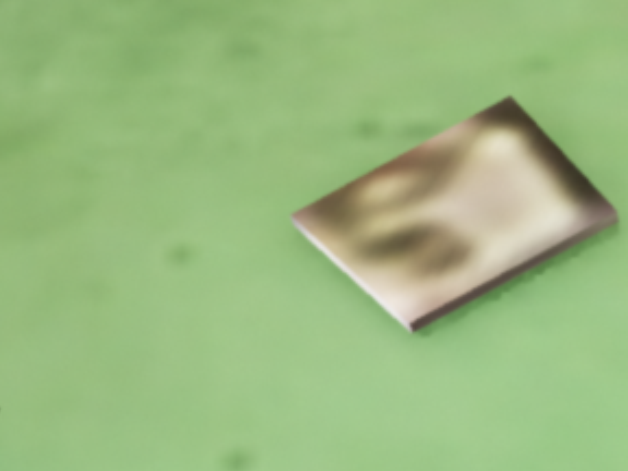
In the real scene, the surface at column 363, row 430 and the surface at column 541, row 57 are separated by 45 mm, point to point.
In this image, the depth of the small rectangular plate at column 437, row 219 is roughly 158 mm.
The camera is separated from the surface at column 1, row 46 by 179 mm.
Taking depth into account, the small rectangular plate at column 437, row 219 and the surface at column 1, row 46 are 48 mm apart.
